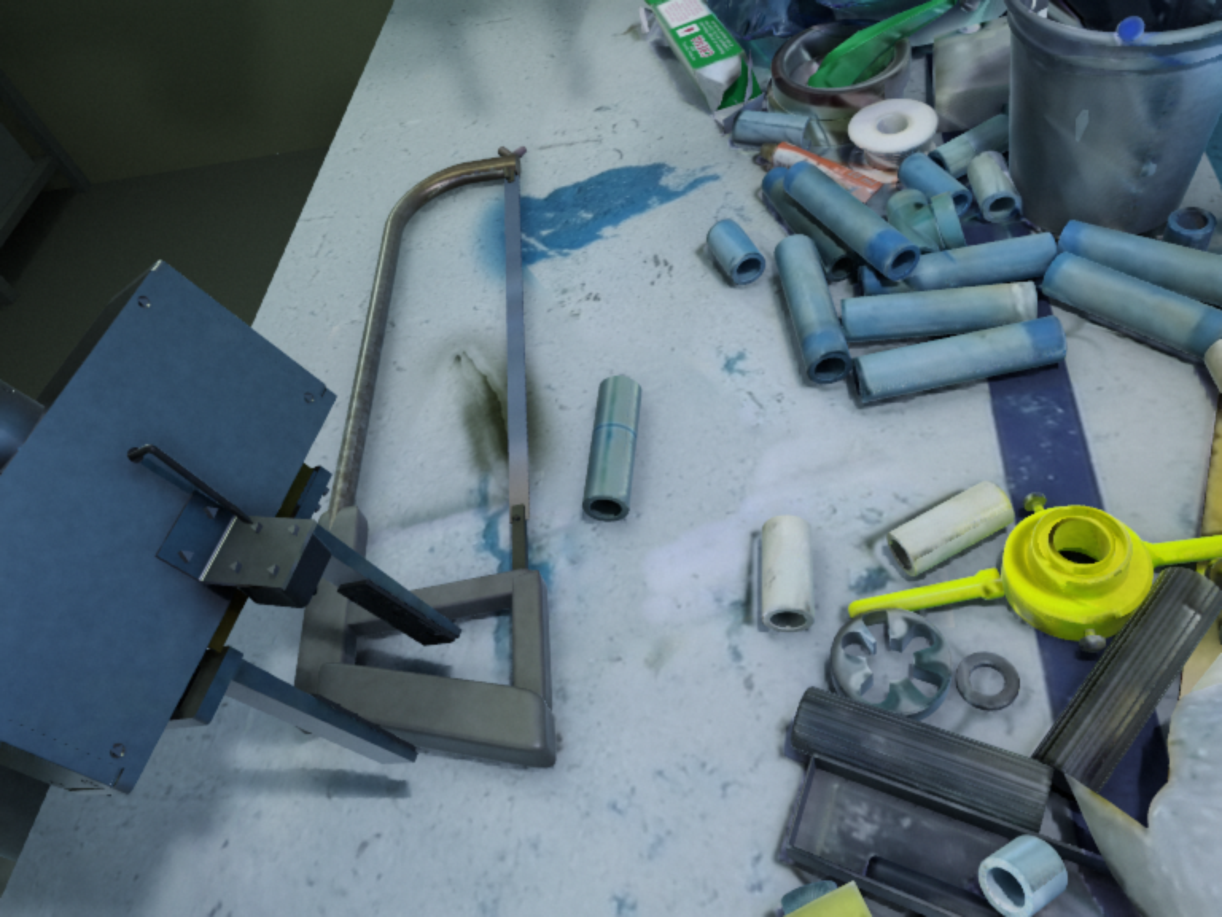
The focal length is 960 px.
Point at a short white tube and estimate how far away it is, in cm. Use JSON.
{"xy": [788, 615], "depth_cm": 43.4}
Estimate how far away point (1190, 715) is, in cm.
33.9
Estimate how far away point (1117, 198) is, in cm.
50.3
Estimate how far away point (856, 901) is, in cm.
33.5
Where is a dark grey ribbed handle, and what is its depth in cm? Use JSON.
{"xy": [1186, 604], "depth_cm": 37.3}
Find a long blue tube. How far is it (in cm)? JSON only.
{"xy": [839, 214], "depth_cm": 53.5}
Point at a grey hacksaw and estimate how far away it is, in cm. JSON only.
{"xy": [498, 714], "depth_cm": 41.4}
